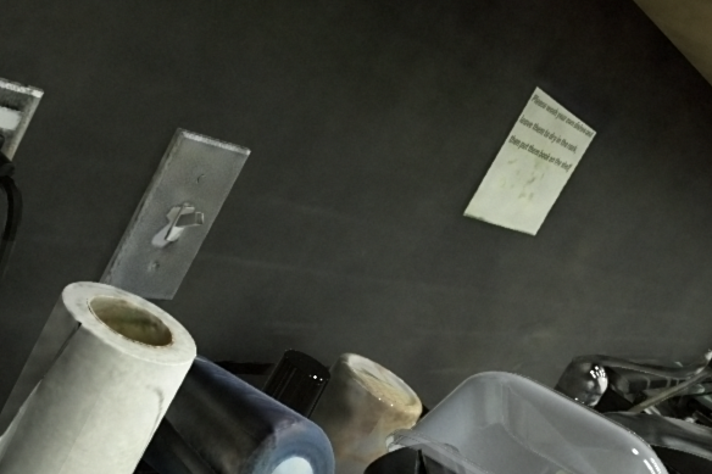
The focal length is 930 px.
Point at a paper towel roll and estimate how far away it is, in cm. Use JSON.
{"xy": [55, 436], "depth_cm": 39.3}
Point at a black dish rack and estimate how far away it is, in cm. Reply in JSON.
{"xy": [204, 469], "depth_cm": 49.8}
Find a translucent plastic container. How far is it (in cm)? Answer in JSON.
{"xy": [552, 467], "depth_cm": 54.5}
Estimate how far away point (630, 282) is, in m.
1.31
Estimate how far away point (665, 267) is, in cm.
140.2
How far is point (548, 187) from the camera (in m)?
0.94
